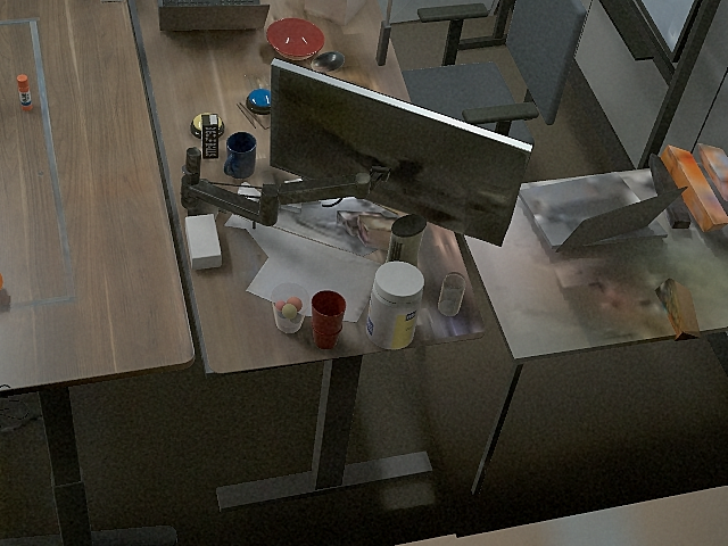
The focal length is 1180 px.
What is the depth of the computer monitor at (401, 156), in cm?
282.6
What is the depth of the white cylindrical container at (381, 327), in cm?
270.7
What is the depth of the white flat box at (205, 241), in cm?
289.3
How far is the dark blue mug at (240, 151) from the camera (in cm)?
316.3
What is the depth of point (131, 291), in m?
2.792
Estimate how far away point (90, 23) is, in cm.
340.3
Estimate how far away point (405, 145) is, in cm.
270.9
